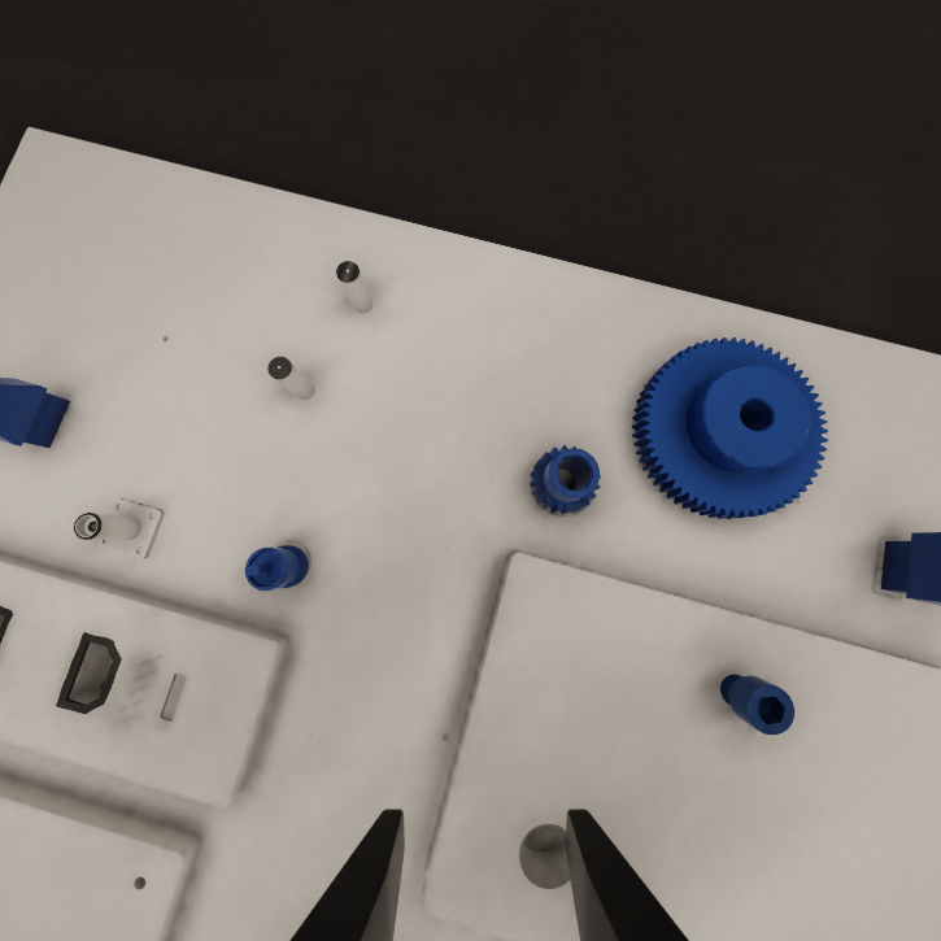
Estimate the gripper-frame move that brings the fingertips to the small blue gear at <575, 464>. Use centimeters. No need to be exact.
right: 3, up: 7, forward: 6
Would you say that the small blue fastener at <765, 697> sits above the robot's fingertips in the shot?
yes
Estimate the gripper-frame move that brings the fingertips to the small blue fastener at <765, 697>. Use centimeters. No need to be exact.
right: 8, up: 1, forward: 3
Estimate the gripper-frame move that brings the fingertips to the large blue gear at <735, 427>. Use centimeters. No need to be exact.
right: 8, up: 9, forward: 5
